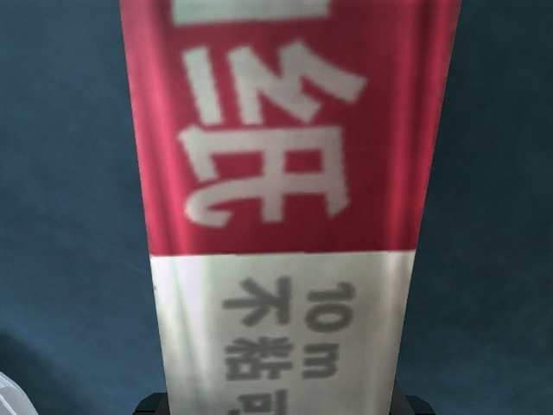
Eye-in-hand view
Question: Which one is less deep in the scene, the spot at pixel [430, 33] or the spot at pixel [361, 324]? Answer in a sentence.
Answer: In the comparison between the spot at pixel [430, 33] and the spot at pixel [361, 324], the closer to the camera is the spot at pixel [430, 33].

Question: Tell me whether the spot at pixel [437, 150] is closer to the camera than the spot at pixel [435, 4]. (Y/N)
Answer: N

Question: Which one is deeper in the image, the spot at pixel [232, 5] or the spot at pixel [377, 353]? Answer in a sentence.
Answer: Of the spot at pixel [377, 353] and the spot at pixel [232, 5], the one farther from the camera is the spot at pixel [377, 353].

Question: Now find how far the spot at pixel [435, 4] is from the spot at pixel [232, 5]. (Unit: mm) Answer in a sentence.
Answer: Measured point to point, the spot at pixel [232, 5] and the spot at pixel [435, 4] are 24 millimeters apart.

